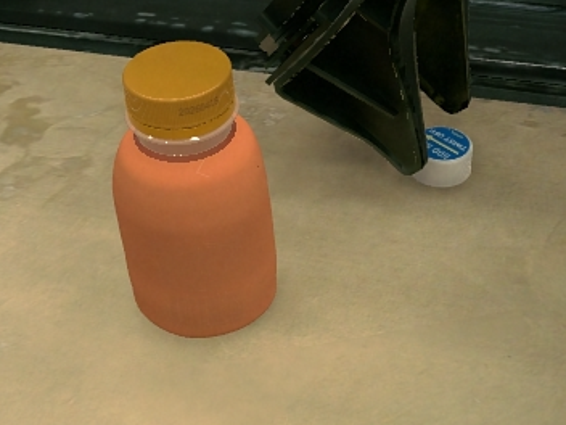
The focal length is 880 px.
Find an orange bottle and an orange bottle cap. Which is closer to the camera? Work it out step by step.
Orange bottle: at (198, 290), depth ≈ 34.3 cm
Orange bottle cap: at (150, 82), depth ≈ 30.7 cm
Depths: 30.7 < 34.3
Answer: orange bottle cap
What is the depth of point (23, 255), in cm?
41.6
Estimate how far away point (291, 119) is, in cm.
47.8
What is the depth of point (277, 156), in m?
0.46
